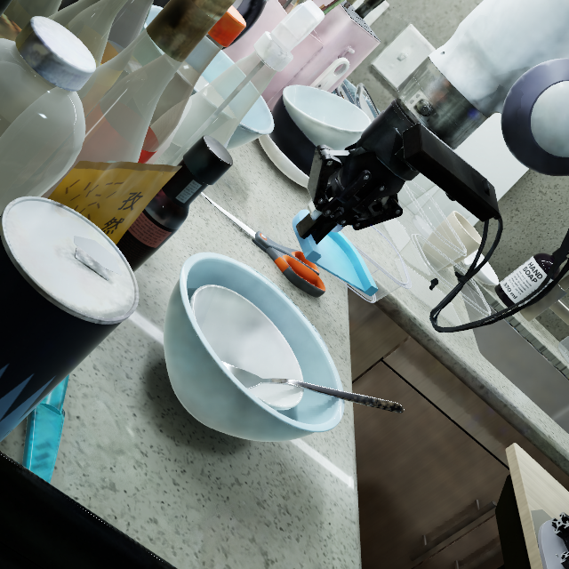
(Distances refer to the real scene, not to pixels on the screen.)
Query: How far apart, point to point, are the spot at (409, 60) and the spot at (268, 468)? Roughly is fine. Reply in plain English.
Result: Best guess: 4ft.
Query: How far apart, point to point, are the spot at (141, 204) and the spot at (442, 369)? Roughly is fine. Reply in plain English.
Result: Best guess: 3ft.
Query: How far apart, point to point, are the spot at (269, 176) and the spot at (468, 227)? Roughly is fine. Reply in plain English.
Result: Best guess: 2ft.
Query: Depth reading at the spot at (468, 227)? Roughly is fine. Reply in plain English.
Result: The depth is 5ft.
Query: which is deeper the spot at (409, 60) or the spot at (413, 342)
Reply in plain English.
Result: Probably the spot at (409, 60).
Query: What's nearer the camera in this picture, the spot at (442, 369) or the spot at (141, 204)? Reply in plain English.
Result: The spot at (141, 204) is nearer.
